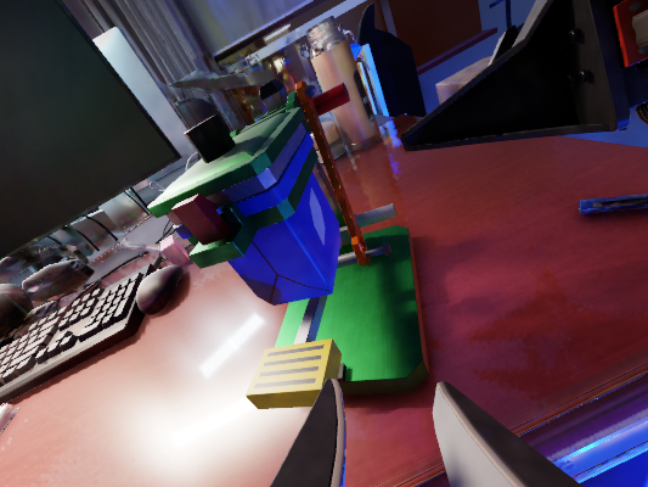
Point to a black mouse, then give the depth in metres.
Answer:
(153,301), 0.378 metres

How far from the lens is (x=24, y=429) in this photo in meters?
0.312

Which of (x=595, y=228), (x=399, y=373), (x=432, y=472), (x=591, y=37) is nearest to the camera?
(x=591, y=37)

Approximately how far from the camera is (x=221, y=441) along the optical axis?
0.198 metres

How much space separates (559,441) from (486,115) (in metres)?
0.154

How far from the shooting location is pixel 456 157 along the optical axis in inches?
14.58

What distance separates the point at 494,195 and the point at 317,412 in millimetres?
283

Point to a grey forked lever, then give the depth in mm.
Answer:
(313,306), 176 mm

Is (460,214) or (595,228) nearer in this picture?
(595,228)

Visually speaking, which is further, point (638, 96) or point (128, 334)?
point (128, 334)

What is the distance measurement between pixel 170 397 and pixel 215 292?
0.135 metres

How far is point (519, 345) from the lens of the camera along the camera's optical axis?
0.546ft

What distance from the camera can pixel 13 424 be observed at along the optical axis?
1.080ft

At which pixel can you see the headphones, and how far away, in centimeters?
(6, 307), 46.6 centimeters

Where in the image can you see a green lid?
(235, 156)

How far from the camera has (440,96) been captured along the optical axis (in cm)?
60.1

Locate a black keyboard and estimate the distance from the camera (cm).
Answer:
(34, 360), 38.6 cm

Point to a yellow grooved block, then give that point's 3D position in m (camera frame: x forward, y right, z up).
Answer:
(300,385), at (0.127, -0.010, -0.063)

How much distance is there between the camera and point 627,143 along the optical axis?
1381mm

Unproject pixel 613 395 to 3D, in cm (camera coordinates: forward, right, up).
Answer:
(13.5, 13.3, -6.9)

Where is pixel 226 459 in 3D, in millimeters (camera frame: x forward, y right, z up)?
(187, -64, -141)

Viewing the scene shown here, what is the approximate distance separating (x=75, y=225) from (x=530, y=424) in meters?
1.154

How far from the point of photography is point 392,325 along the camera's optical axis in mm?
192
